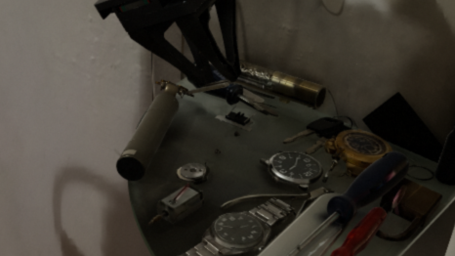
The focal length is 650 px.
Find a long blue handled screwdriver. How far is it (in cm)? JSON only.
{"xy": [373, 184], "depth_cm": 47.0}
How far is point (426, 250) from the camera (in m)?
0.619
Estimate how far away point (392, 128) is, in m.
0.580
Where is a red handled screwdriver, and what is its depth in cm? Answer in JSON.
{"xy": [350, 250], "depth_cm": 43.5}
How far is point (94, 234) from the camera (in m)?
1.008
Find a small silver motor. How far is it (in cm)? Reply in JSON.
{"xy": [169, 206], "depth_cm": 45.6}
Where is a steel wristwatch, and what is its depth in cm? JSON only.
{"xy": [237, 240], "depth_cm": 43.3}
